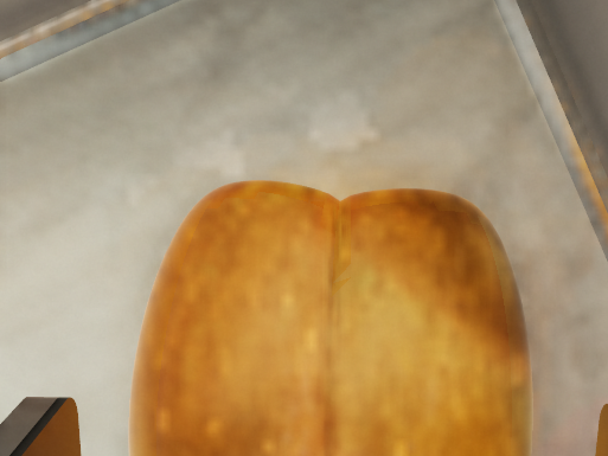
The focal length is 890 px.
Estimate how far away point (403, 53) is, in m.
0.204
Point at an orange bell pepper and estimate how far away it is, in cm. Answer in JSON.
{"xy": [319, 313], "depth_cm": 14.3}
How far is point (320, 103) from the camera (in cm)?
20.4
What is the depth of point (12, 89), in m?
0.201
